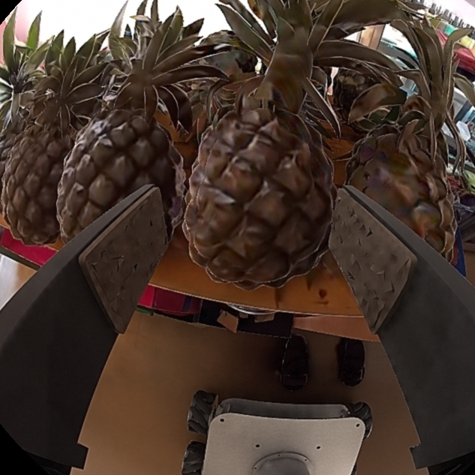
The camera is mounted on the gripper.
Prompt: Please report the left/right offset of the pineapple at (288, 187) from the gripper.
Response: right by 1.9 cm

Prompt: Which way is the spot at (147, 54) from the hand, and how far along each of the hand's axes?
Response: left by 6.8 cm, up by 8.8 cm, forward by 7.6 cm

Prompt: What's the forward offset of the spot at (362, 173) from the fingertips along the tool axis?
Response: 5.4 cm

Prompt: fingertips to the pineapple at (288, 187), forward component along the gripper's pointing direction only?
Response: 2.7 cm

Prompt: Estimate how far the spot at (148, 171) sits to the left or right of the gripper tips.
Response: left by 5.6 cm

Prompt: The spot at (362, 173) sits on which side of the fingers, left or right?
Response: right

